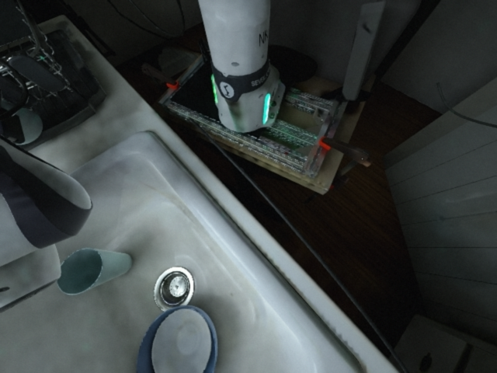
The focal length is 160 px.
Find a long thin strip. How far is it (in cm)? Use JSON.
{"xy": [295, 230], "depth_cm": 22.1}
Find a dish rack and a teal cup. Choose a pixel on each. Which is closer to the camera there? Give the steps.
Dish rack: at (35, 71), depth ≈ 31.9 cm
Teal cup: at (86, 269), depth ≈ 38.9 cm
Compare the depths: 31.9 < 38.9
Closer to the camera: dish rack
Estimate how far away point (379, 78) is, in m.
0.54
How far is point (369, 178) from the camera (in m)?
1.29
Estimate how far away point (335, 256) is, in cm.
109.1
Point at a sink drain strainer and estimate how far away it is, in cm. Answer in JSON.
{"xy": [175, 293], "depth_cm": 46.0}
